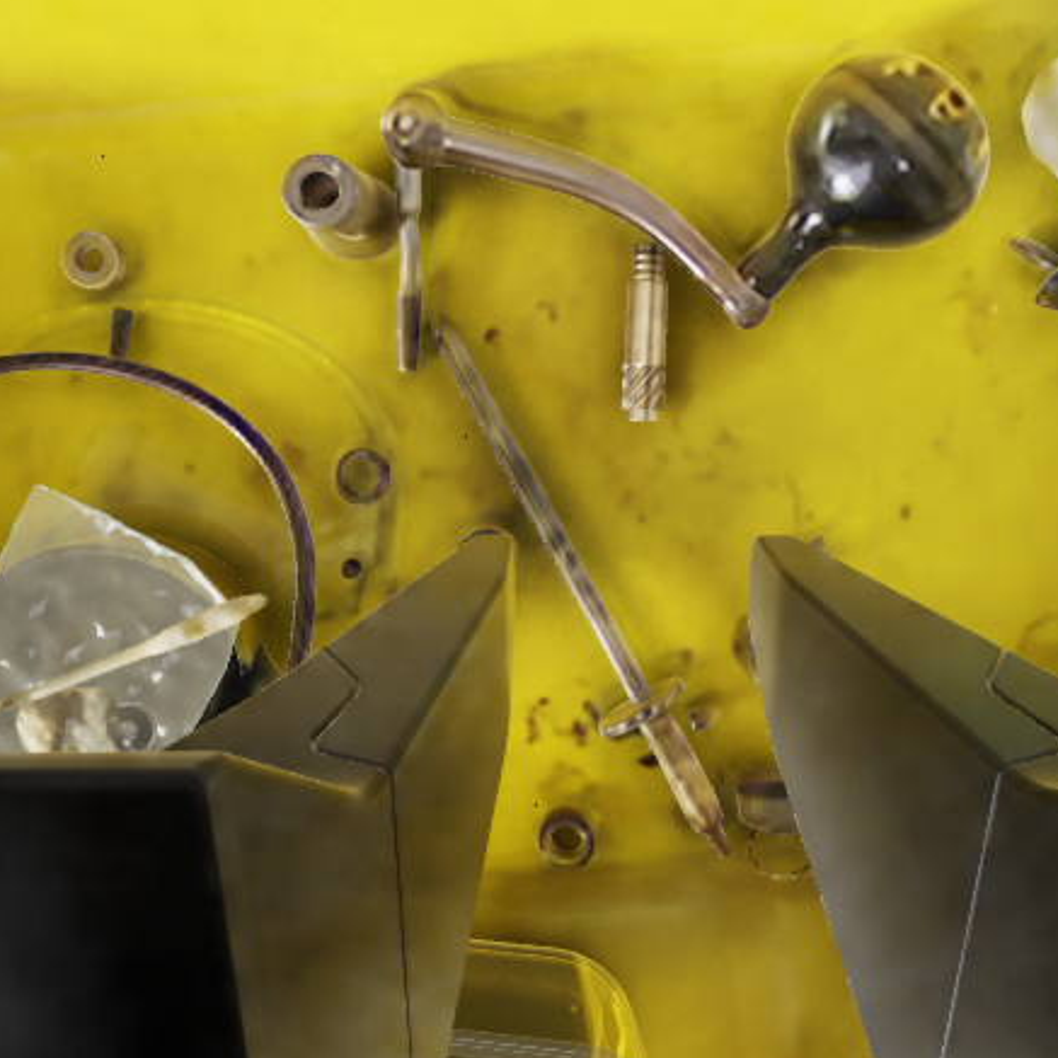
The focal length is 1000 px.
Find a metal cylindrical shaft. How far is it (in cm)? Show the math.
Pixel: (647, 378)
Edges: (642, 421), (647, 242)
Span in pixels = √((647 - 642)² + (421 - 242)²) = 179 px
Real span ≈ 3.3 cm
Distance = focal length · real span / span in pixels = 1000 · 3.3 / 179 = 18.4 cm
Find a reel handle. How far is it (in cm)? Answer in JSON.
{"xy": [894, 182], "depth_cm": 16.0}
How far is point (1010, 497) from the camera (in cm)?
19.5
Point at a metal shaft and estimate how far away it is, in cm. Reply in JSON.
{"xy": [497, 434], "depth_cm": 18.8}
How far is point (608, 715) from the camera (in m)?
0.191
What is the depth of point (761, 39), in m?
0.185
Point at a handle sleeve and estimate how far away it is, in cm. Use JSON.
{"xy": [328, 187], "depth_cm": 17.3}
